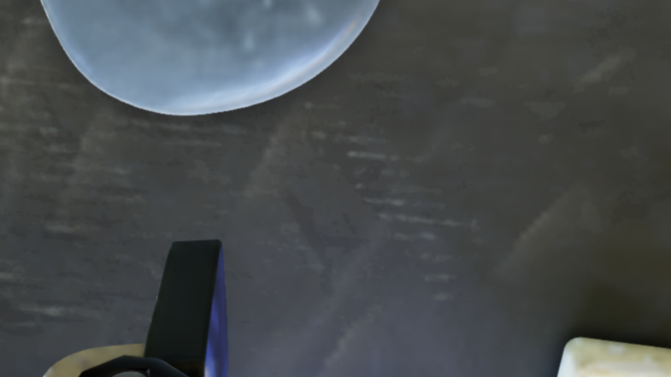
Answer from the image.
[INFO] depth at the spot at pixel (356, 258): 26 centimeters
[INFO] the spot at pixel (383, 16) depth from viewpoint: 24 centimeters
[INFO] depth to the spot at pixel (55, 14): 20 centimeters
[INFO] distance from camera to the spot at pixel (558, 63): 24 centimeters
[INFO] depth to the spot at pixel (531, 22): 24 centimeters
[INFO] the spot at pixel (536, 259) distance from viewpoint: 26 centimeters
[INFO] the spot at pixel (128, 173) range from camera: 25 centimeters
